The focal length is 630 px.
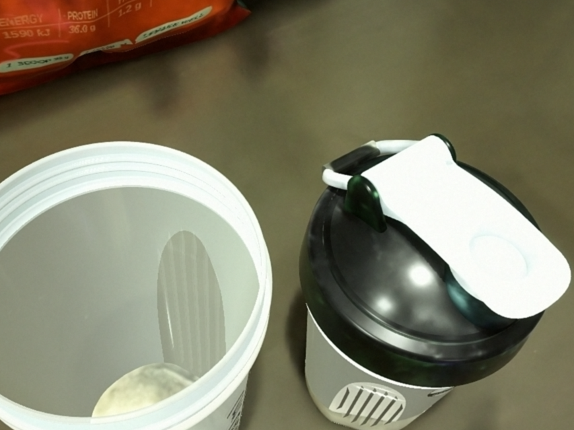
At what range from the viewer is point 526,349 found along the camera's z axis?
0.371 metres

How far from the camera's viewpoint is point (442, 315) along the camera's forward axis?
214mm

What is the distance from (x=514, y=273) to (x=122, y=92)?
1.114 ft

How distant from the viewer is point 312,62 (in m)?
0.496

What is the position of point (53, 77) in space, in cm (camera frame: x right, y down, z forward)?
(-17.2, -10.1, 46.5)

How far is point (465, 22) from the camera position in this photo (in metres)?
0.536

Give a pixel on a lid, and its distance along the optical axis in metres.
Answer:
[384, 239], 0.223 metres

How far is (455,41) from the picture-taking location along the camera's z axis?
1.710 ft

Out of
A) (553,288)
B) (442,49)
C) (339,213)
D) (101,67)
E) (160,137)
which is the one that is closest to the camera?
(553,288)

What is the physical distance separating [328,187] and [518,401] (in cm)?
19.1

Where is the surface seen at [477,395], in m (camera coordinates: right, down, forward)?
(0.107, 0.102, 0.353)

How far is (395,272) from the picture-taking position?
0.217 m

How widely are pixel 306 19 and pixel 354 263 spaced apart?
351 mm

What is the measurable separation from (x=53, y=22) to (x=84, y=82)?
7.0cm

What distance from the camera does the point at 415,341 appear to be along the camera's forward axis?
0.702ft

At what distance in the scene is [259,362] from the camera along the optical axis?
1.166 feet

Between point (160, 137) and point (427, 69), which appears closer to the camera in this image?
point (160, 137)

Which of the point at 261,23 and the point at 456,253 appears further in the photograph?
the point at 261,23
